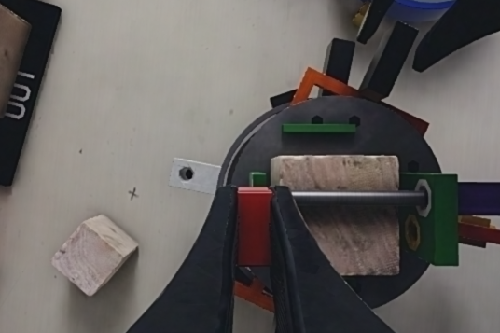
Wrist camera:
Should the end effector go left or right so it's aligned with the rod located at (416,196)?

It's right for the rod located at (416,196).

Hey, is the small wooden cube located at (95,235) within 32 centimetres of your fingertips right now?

Yes.

